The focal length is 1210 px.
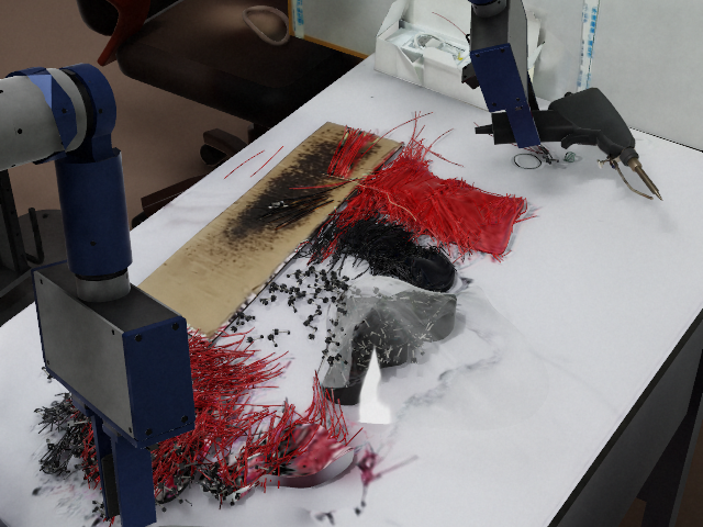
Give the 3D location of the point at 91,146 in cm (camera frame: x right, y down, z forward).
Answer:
(-16.8, -7.5, 78.2)

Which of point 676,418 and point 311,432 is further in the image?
point 676,418

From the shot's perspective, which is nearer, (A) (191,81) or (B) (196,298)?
(B) (196,298)

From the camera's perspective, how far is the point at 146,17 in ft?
7.57

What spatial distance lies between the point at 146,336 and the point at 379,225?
0.63 meters

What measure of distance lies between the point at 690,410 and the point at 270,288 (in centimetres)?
69.5

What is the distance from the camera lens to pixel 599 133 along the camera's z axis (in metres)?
1.40

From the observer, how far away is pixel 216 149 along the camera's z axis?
2762 mm

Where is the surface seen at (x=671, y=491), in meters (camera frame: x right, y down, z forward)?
(0.471, 0.335, 1.783)

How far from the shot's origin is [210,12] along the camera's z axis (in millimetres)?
2389

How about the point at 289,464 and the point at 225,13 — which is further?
the point at 225,13

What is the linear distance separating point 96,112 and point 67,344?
7.16 inches

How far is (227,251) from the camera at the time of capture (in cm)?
134.2

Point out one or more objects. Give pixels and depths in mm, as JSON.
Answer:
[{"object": "dark grey soldering gun", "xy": [589, 107], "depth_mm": 1427}, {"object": "tan rectangular board", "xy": [253, 249], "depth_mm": 1346}, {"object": "loose black components", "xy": [326, 281], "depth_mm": 1305}]

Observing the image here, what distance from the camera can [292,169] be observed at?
147.0 cm

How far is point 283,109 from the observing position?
7.084 ft

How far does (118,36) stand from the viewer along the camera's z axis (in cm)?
227.4

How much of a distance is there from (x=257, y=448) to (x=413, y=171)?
0.47 metres
